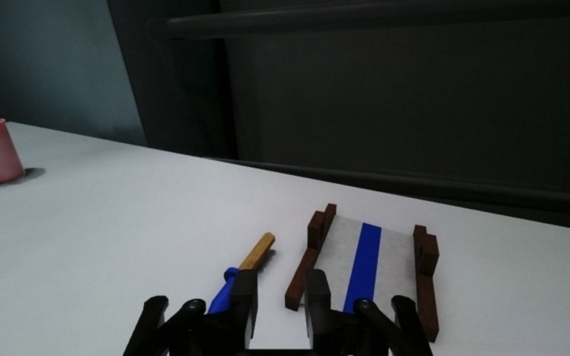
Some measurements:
<question>Point 119,184, relative to the gripper: left side or right side?</question>
<answer>left</answer>
<question>Left/right offset of point 274,173 with respect to the end effector?</question>
<answer>left by 13 mm</answer>
<question>Point 44,221 right of the gripper? Answer yes or no.</question>
<answer>no</answer>
